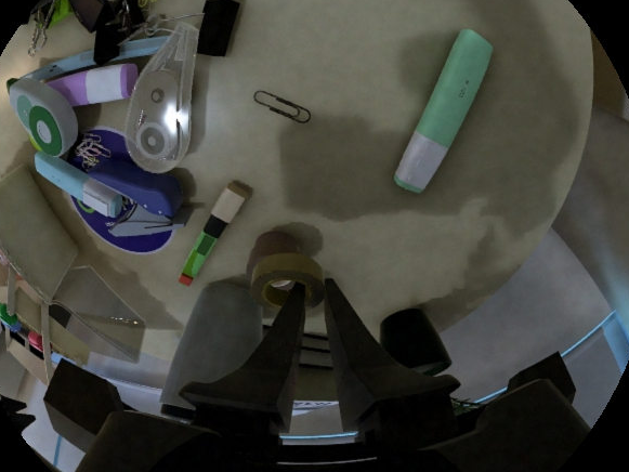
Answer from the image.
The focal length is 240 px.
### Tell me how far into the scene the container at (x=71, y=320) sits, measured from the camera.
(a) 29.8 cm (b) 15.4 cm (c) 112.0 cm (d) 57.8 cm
a

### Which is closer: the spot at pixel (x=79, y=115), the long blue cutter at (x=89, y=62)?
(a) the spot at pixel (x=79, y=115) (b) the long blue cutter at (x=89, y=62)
b

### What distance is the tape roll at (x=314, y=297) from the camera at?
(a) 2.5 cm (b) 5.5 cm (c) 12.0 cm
c

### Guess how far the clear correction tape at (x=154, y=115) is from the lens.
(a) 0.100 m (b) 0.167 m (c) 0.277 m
a

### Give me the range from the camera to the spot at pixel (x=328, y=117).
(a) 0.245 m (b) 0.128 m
b

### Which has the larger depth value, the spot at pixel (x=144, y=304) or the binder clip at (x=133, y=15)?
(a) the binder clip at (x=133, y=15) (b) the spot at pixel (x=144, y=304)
b

